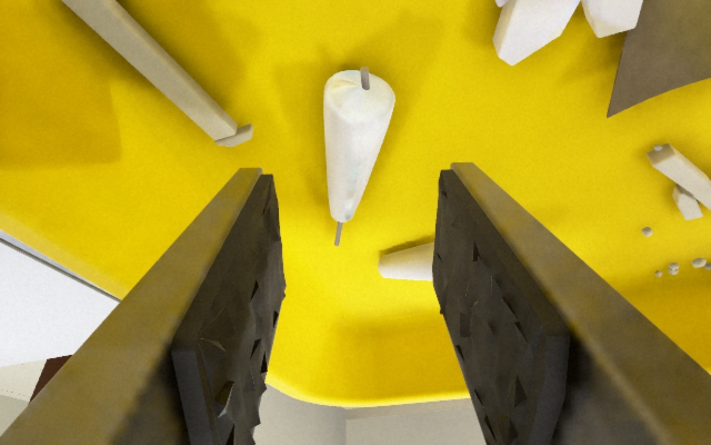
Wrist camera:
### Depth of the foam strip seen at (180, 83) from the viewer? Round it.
Looks like 10 cm.

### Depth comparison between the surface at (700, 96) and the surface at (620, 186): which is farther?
The surface at (620, 186) is farther.

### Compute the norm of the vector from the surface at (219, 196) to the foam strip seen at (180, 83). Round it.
5 cm

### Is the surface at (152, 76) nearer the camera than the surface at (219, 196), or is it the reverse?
That would be the surface at (219, 196).

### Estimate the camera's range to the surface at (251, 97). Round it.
It's about 11 cm away.

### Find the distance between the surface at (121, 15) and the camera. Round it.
Approximately 9 cm.

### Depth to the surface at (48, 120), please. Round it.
Its depth is about 9 cm.

